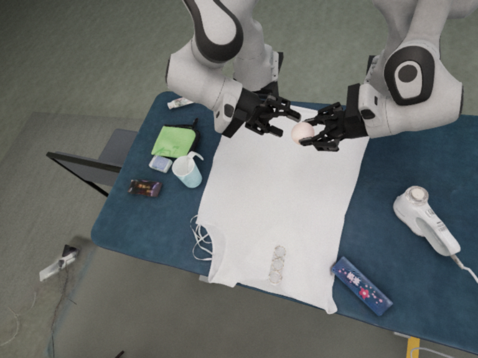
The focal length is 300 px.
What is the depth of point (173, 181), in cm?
106.3
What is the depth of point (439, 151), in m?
0.925
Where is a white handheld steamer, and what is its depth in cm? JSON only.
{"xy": [419, 224], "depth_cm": 80.6}
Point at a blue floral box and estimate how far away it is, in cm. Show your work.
Location: (373, 298)
Endpoints: (354, 293), (368, 279)
Apparent span = sqrt((368 - 354)^2 + (293 - 279)^2) = 20 px
Physical span: about 5.2 cm
Depth = focal length * physical span / apparent span = 300 * 5.2 / 20 = 78.0 cm
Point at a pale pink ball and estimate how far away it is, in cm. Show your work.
Location: (297, 132)
Endpoints: (292, 138), (311, 126)
Apparent span = sqrt((311 - 292)^2 + (138 - 126)^2) = 22 px
Physical span: about 5.9 cm
Depth = focal length * physical span / apparent span = 300 * 5.9 / 22 = 80.5 cm
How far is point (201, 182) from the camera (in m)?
1.038
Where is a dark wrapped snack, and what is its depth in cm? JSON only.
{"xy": [150, 185], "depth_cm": 105.2}
